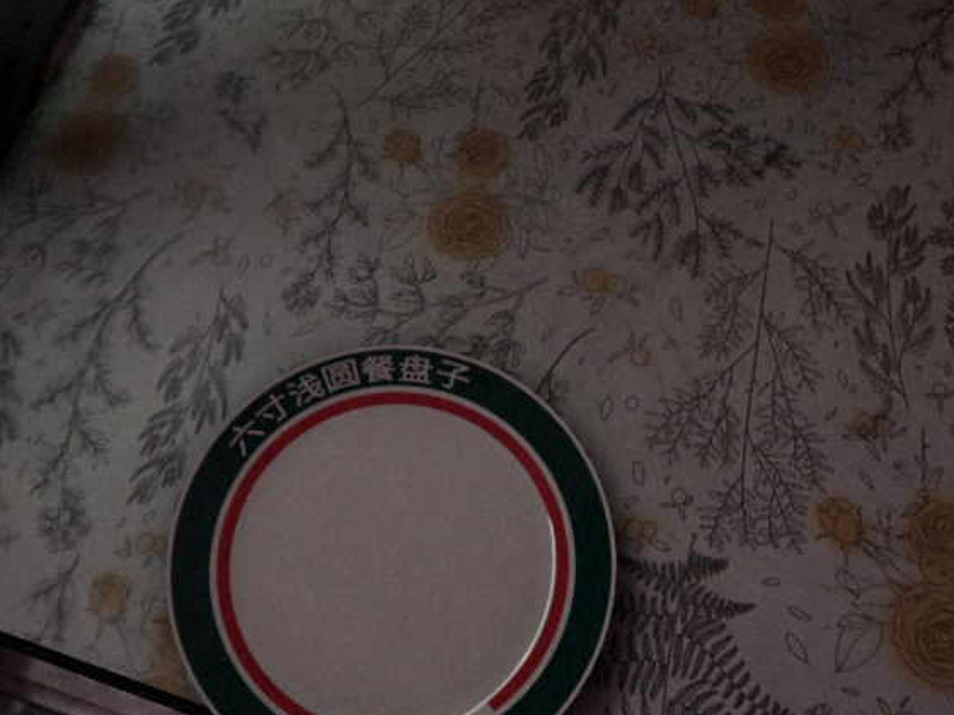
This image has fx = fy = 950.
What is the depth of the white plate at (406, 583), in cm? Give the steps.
Actual size ≈ 18.1 cm
Edge pixels: (166, 572), (616, 572)
Apparent size = 616 − 166 = 450 px
Depth = focal length × actual size ÷ apparent size = 950 × 18.1 ÷ 450 = 38.2 cm
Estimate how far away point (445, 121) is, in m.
0.477
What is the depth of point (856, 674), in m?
0.367
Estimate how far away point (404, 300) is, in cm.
44.2
